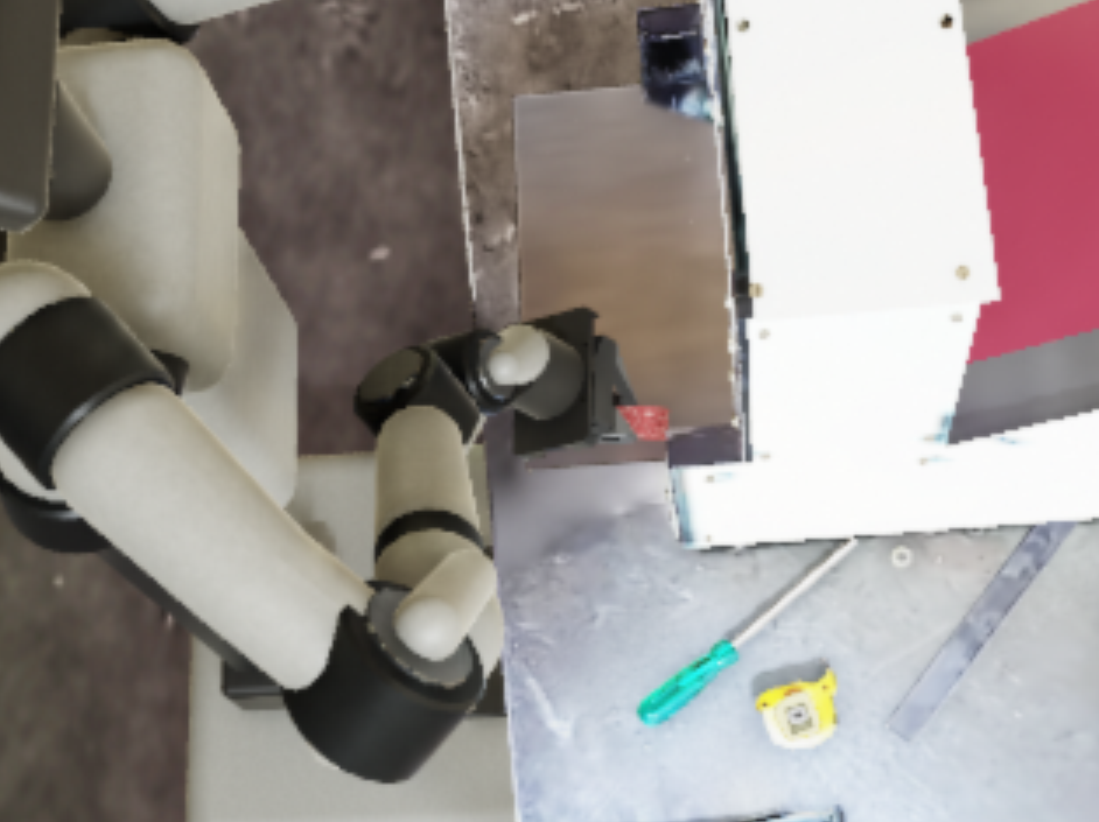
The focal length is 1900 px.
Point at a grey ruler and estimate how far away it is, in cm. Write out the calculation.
Pixel: (992, 613)
Endpoints: (898, 734), (1057, 521)
Span in pixels = √((1057 − 898)² + (734 − 521)²) = 266 px
True span ≈ 21.5 cm
Depth = focal length × true span / span in pixels = 1900 × 21.5 / 266 = 153.6 cm
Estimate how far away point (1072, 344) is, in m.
1.327
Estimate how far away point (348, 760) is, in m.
0.941
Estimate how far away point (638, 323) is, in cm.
147.4
